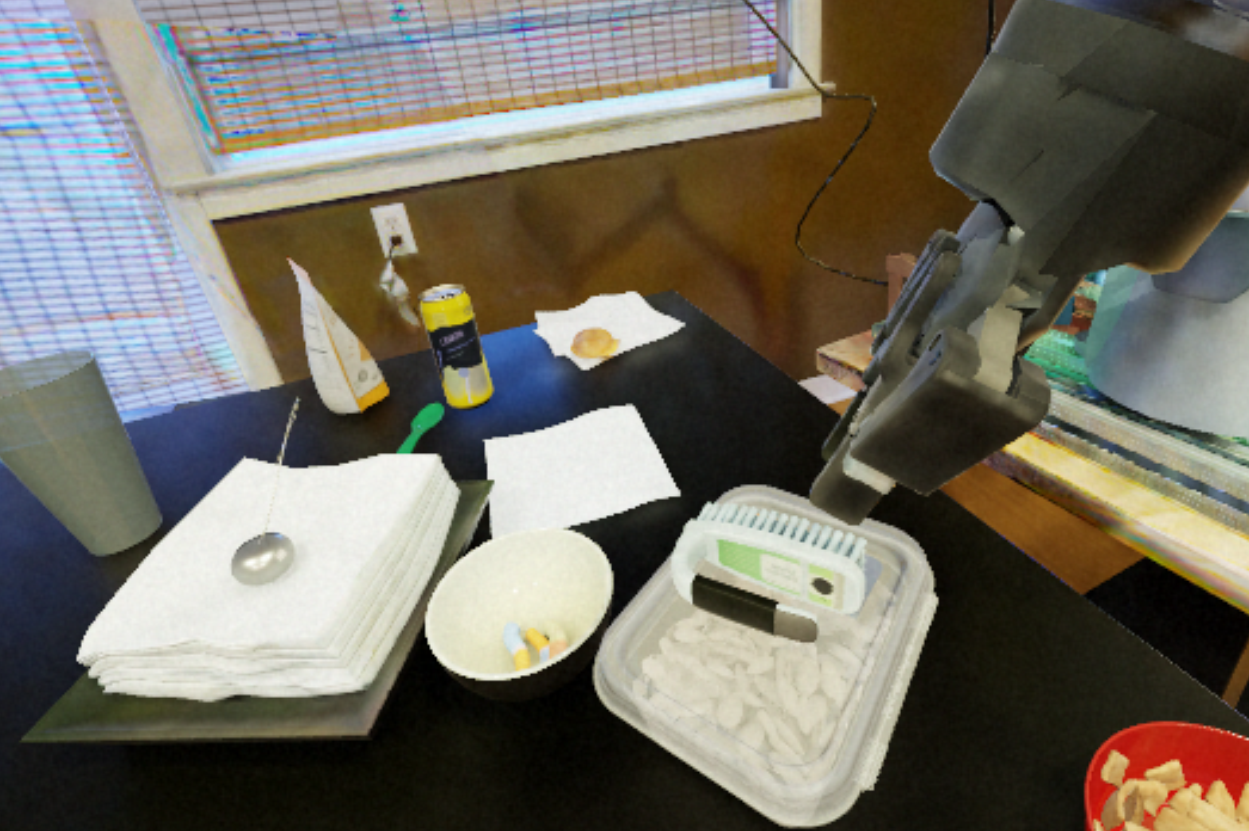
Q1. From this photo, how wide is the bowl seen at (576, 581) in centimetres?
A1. 11.3 centimeters

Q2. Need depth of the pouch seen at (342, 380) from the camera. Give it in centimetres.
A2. 70.4 centimeters

